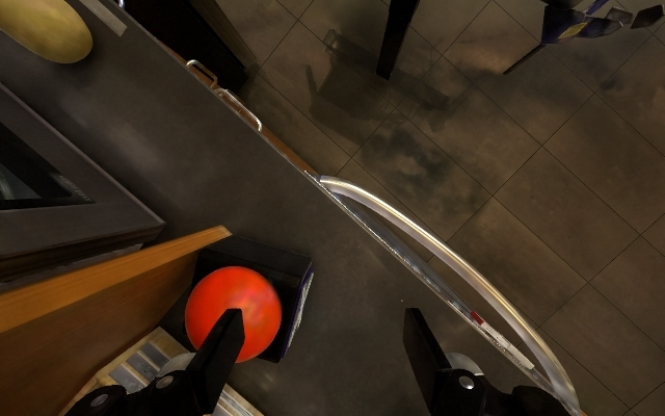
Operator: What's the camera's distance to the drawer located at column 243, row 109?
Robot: 39.2 centimeters
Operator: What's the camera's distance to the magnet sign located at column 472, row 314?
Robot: 37.3 centimeters
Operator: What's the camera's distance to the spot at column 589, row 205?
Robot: 107.8 centimeters
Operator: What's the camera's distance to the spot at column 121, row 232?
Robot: 23.8 centimeters
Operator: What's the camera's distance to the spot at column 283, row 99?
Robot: 112.9 centimeters
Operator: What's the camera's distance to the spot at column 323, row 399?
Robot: 32.3 centimeters
